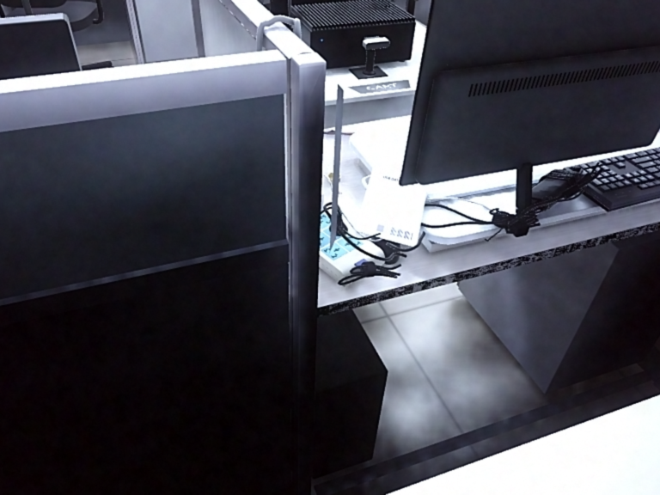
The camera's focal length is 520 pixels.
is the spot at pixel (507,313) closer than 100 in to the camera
Yep
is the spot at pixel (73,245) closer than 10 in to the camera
Nope
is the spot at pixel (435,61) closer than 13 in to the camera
Nope
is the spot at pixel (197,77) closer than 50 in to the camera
Yep
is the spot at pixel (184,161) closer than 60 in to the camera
Yep
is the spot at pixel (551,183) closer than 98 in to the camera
Yep
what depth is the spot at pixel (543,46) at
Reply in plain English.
The depth is 32.7 in.
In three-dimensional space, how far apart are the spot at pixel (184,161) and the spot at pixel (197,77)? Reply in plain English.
4.4 in or so.
